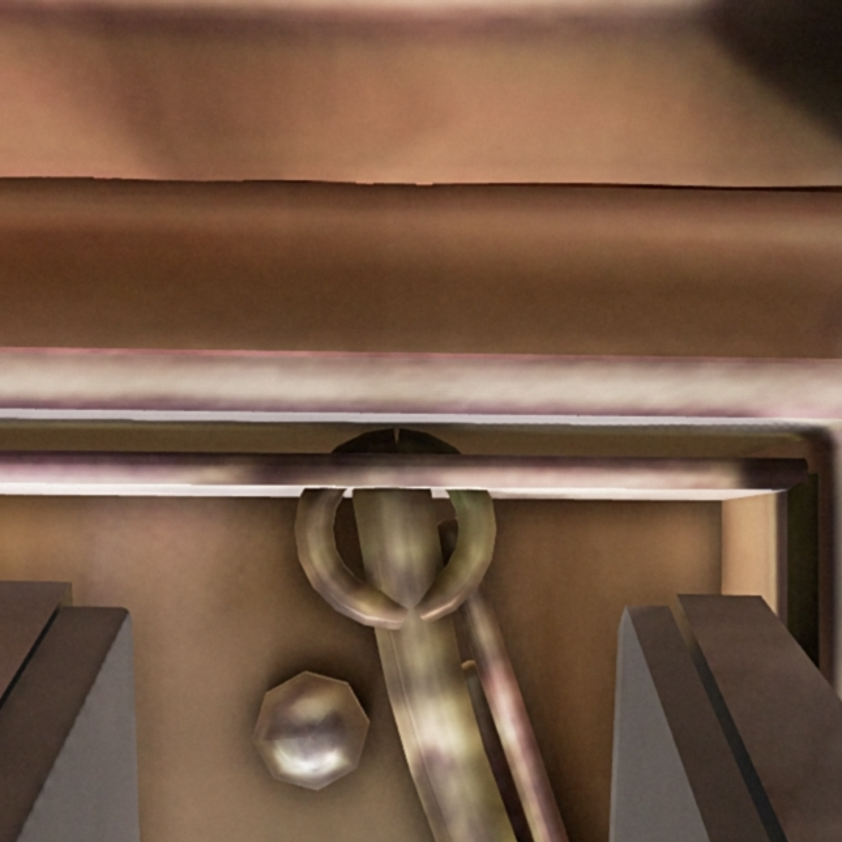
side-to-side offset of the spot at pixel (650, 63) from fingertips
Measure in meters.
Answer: right by 0.014 meters
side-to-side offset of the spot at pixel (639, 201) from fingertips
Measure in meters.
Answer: right by 0.015 meters
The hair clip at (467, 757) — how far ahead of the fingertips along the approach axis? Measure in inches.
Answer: roughly 0.7 inches
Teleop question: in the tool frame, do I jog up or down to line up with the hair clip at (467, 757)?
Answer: down
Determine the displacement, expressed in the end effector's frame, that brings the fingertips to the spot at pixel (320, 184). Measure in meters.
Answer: left by 0.003 meters, up by 0.024 meters, forward by 0.024 meters
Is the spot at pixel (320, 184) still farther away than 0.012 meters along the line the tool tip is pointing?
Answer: yes
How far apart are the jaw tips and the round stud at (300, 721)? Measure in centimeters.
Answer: roughly 3.0 centimeters
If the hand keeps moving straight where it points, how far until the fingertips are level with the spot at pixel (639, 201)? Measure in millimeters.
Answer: roughly 24 millimeters
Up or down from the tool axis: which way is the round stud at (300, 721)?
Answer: down
